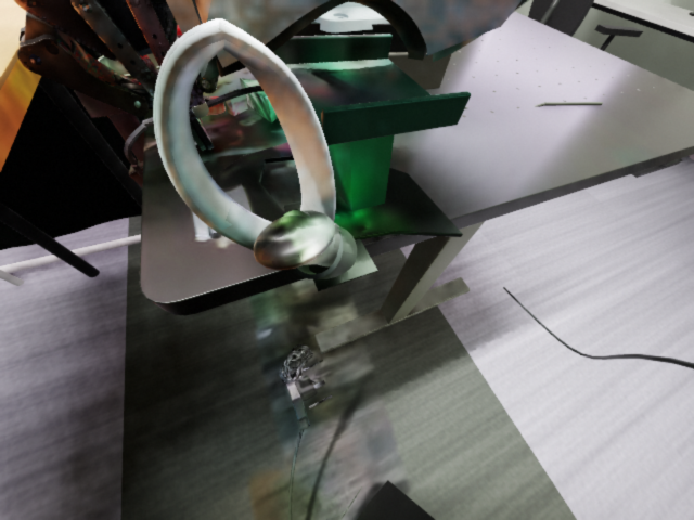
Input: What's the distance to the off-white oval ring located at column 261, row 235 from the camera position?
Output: Around 5.1 inches.
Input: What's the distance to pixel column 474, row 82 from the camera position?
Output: Around 15.2 inches.
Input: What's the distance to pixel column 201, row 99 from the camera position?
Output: Around 7.8 inches.
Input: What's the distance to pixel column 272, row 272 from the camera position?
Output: Around 6.7 inches.
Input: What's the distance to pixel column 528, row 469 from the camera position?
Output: Around 32.1 inches.
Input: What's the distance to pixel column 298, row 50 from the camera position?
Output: Around 6.7 inches.
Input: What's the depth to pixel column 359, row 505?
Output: Around 28.7 inches.
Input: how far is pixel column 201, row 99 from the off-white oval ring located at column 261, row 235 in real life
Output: Around 6.1 inches.
